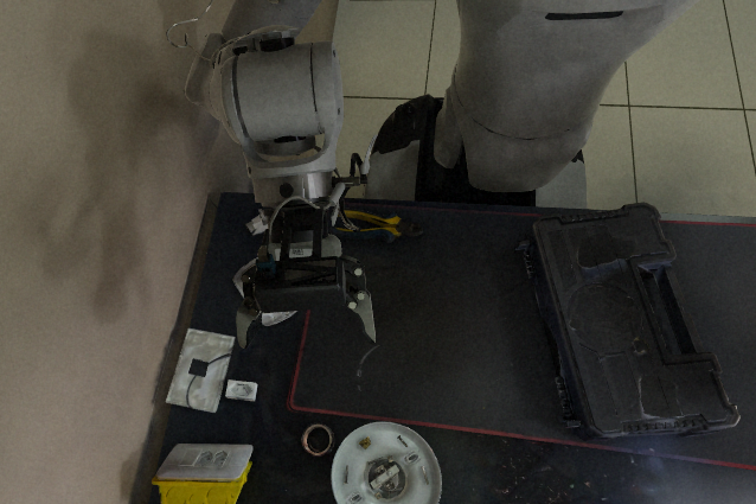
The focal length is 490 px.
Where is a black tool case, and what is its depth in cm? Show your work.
Pixel: (595, 365)
Edges: (596, 212), (654, 435)
Size in pixels = sqrt((654 - 596)**2 + (435 - 212)**2) = 230 px
True size ~ 30.9 cm
Depth = focal length * true size / size in pixels = 490 * 30.9 / 230 = 65.8 cm
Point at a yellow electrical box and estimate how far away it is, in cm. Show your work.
Pixel: (192, 465)
Edges: (154, 476), (246, 479)
Size in pixels = sqrt((246 - 154)**2 + (479 - 476)**2) = 92 px
True size ~ 12.1 cm
Depth = focal length * true size / size in pixels = 490 * 12.1 / 92 = 64.4 cm
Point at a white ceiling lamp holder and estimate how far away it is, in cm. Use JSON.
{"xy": [386, 444], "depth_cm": 65.7}
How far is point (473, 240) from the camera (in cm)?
79.0
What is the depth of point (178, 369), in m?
0.771
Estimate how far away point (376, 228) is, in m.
0.800
